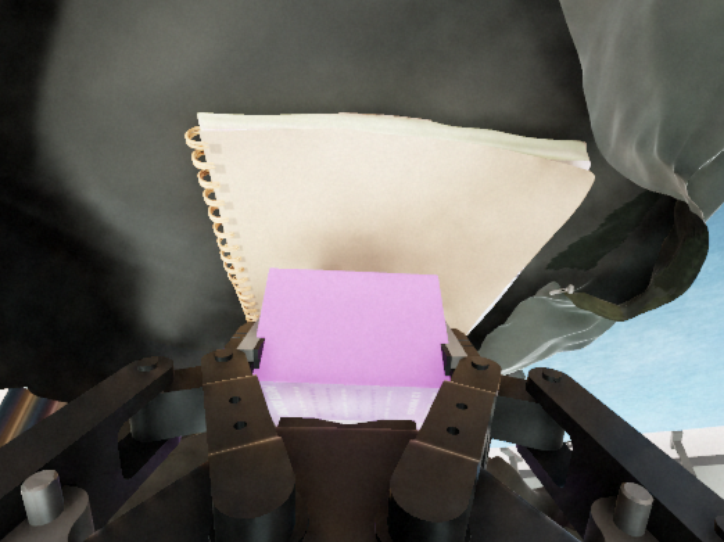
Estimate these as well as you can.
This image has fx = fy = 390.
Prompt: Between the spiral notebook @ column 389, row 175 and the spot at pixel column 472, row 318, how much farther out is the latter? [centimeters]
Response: 8.5 cm

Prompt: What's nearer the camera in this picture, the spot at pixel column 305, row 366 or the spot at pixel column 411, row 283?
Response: the spot at pixel column 305, row 366

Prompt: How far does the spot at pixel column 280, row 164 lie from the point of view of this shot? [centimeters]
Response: 13.7 cm

